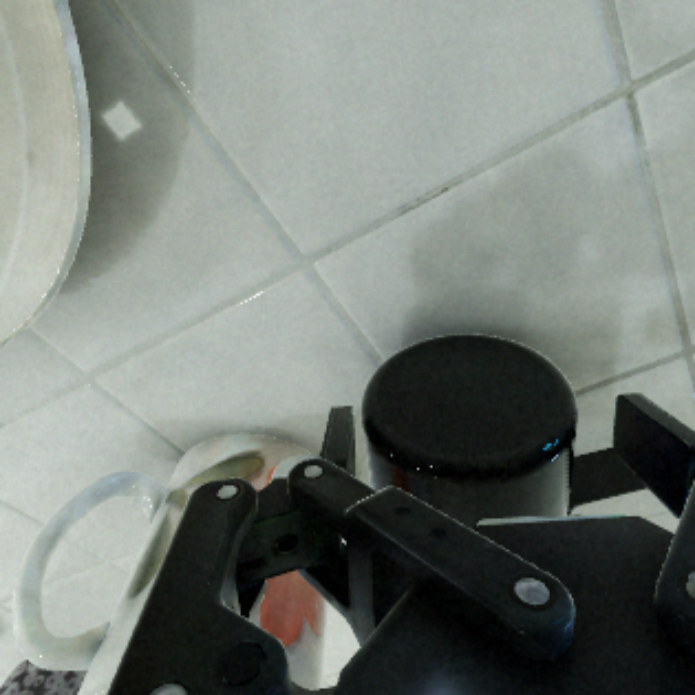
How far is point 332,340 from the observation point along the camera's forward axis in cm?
19.1

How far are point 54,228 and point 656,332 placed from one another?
0.680ft

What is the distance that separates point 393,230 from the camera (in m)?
0.16

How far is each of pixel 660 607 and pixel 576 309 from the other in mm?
128

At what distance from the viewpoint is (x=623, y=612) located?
2.75 inches

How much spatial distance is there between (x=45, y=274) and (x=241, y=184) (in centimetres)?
6.2

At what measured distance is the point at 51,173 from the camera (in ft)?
0.43

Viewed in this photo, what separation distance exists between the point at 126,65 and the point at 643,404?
0.18 meters

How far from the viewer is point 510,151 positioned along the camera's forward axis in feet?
0.46

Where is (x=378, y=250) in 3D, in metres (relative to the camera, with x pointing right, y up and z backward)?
(0.012, 0.035, -0.165)

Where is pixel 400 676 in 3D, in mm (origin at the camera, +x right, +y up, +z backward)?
(8, -43, -65)

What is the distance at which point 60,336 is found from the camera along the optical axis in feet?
0.65

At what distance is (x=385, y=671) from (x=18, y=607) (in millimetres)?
165

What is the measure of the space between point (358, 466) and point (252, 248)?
0.12 m

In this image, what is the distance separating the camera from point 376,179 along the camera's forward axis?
15.0cm

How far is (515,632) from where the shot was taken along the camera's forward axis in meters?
0.06

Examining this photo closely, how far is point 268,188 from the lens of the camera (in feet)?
0.51

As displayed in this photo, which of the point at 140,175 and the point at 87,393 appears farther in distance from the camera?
the point at 87,393

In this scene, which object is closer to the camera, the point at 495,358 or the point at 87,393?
the point at 495,358

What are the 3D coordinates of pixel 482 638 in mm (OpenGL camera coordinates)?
(20, -41, -69)
